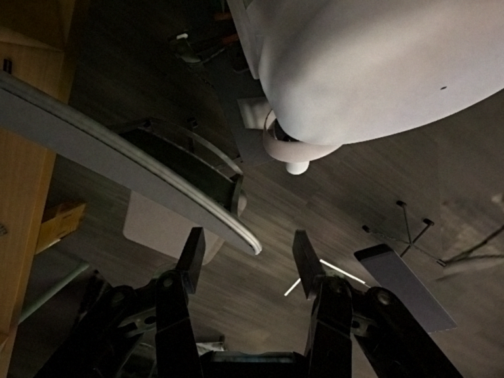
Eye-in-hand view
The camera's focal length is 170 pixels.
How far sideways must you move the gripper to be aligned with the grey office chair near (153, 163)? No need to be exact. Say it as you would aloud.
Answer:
Eight centimetres left
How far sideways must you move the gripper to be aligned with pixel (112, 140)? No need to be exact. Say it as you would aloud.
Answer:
Eleven centimetres left
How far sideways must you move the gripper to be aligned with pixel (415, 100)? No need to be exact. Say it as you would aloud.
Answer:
Nine centimetres right
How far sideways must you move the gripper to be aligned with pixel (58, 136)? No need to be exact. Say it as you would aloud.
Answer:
Seventeen centimetres left
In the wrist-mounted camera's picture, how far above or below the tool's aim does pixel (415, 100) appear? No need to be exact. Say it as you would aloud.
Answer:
Nine centimetres up
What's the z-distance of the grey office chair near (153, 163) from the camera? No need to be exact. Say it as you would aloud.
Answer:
Fourteen centimetres
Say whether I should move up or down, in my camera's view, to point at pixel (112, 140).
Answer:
Up
